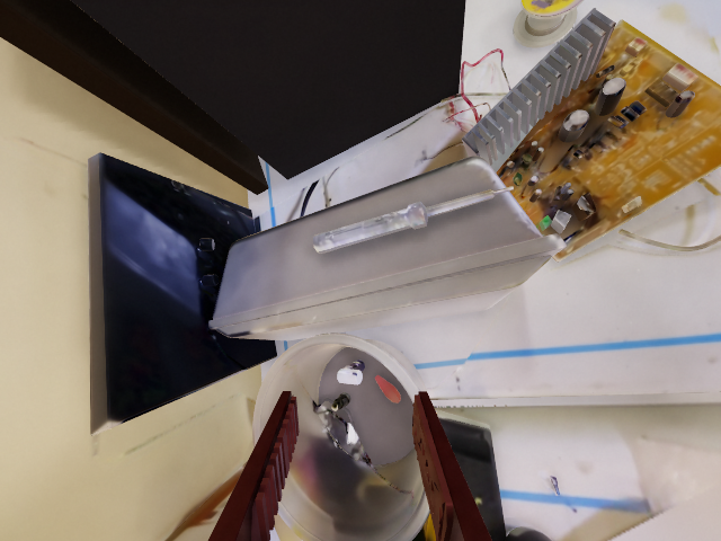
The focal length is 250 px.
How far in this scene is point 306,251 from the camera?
0.207m

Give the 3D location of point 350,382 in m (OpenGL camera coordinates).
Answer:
(-0.008, -0.098, -0.216)

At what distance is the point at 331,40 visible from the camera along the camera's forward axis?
0.181 metres

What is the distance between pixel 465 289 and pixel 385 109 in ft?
0.683

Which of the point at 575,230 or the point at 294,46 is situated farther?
the point at 575,230

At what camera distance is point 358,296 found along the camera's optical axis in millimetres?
176

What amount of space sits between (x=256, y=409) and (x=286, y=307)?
93mm

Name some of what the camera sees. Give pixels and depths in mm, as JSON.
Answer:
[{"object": "clear screwdriver", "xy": [382, 225], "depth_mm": 168}, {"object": "dark rectangular panel", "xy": [154, 260], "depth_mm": 206}]

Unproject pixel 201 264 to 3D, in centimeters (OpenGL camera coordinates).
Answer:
(-15.8, 0.6, -24.5)

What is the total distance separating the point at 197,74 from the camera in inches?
6.98

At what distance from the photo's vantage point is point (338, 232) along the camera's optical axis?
0.178 meters

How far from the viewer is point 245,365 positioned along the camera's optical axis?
25.5cm

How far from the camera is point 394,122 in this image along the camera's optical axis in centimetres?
27.3

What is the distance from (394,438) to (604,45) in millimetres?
350

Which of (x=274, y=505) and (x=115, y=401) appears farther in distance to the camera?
(x=115, y=401)

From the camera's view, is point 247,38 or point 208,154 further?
point 208,154

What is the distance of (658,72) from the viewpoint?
0.175m

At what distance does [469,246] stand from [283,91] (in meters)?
0.195
